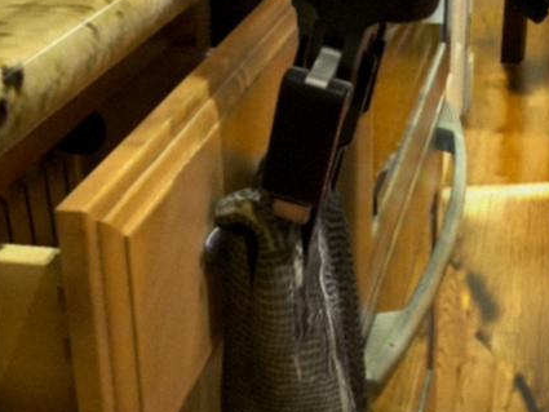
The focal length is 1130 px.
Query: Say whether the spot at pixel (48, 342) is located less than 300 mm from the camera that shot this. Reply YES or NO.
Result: NO
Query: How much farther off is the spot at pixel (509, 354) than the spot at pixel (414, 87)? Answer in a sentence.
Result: Subtracting the depth of the spot at pixel (414, 87) from that of the spot at pixel (509, 354) gives 827 mm.
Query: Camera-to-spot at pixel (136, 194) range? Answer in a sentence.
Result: Relative to the camera, the spot at pixel (136, 194) sits at a depth of 428 mm.
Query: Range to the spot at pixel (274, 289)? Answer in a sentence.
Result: From where the picture was taken, the spot at pixel (274, 289) is about 505 mm away.
